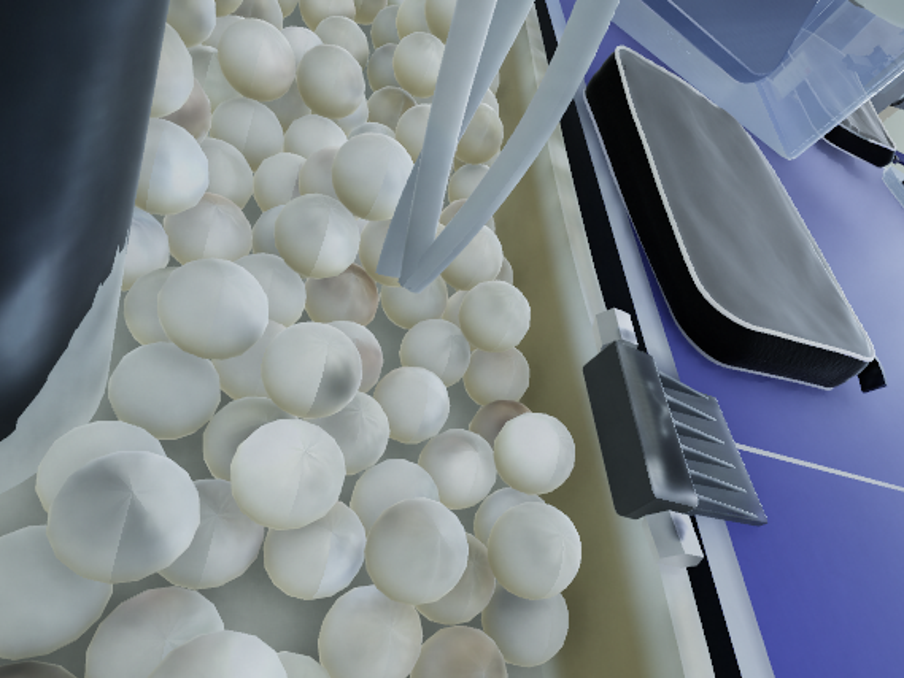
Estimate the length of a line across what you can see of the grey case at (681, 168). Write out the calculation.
Physical span ~ 27.7 cm
Edge pixels: (615, 49), (802, 384)
Span in the image = sqrt((802 - 615)**2 + (384 - 49)**2) = 384 px
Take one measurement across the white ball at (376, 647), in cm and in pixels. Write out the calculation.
Physical span ~ 3.7 cm
Edge pixels: (324, 619), (412, 666)
Span in the image = sqrt((412 - 324)**2 + (666 - 619)**2) = 100 px
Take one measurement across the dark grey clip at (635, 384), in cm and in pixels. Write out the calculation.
Physical span ~ 10.8 cm
Edge pixels: (605, 311), (691, 515)
Span in the image = sqrt((691 - 605)**2 + (515 - 311)**2) = 221 px
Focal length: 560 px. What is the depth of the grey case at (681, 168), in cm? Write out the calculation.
Distance from the camera = focal length * physical span / span in the image = 560 * 27.7 / 384 = 40.4 cm
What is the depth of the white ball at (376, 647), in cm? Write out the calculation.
Distance from the camera = focal length * physical span / span in the image = 560 * 3.7 / 100 = 20.7 cm
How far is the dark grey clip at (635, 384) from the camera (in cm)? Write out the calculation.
Distance from the camera = focal length * physical span / span in the image = 560 * 10.8 / 221 = 27.4 cm
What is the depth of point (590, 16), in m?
0.096
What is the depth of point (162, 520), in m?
0.159
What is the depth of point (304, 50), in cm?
34.9
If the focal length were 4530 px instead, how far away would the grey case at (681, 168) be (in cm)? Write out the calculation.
Distance from the camera = focal length * physical span / span in the image = 4530 * 27.7 / 384 = 326.8 cm
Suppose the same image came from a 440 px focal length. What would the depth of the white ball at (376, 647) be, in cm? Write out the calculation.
Distance from the camera = focal length * physical span / span in the image = 440 * 3.7 / 100 = 16.3 cm
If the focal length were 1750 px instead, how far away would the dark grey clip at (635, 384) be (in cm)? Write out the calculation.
Distance from the camera = focal length * physical span / span in the image = 1750 * 10.8 / 221 = 85.5 cm
